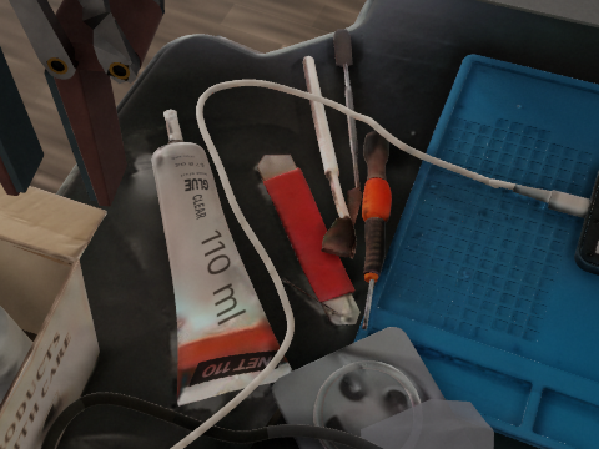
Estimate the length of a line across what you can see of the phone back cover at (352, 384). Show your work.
Real span ~ 4.3 cm
Edges: (337, 350), (371, 425)
Span in pixels = sqrt((371 - 337)**2 + (425 - 350)**2) = 82 px
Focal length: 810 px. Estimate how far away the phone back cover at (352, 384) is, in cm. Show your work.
Depth = focal length * real span / span in pixels = 810 * 4.3 / 82 = 42.5 cm
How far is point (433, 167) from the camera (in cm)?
49.3
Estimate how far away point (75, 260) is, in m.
0.37
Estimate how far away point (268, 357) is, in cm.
43.5
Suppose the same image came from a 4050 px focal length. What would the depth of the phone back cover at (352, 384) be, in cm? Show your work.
Depth = focal length * real span / span in pixels = 4050 * 4.3 / 82 = 212.4 cm
